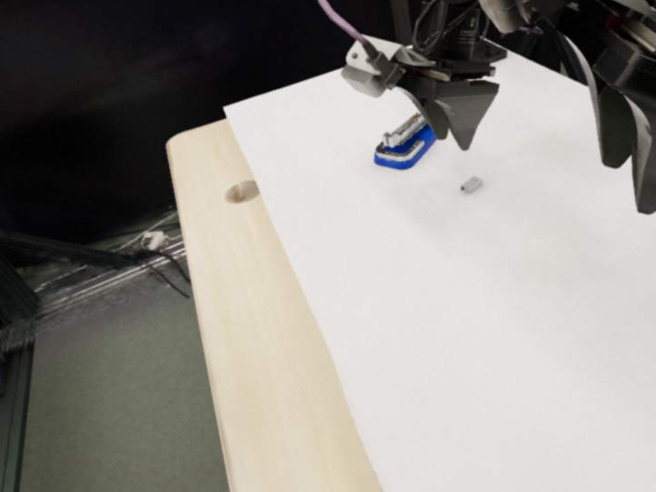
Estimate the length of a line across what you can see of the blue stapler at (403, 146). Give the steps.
Real span ≈ 5.3 cm
Endpoints: (393, 131), (415, 164)
Span in the image = sqrt((415 - 393)^2 + (164 - 131)^2) = 40 px
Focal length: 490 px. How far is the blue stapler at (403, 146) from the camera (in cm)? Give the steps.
Depth = focal length * real span / span in the image = 490 * 5.3 / 40 = 64.9 cm
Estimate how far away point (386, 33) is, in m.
1.912
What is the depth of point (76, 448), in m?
1.109
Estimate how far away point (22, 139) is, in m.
1.463
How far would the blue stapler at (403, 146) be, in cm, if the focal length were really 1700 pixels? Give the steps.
Depth = focal length * real span / span in the image = 1700 * 5.3 / 40 = 225.2 cm
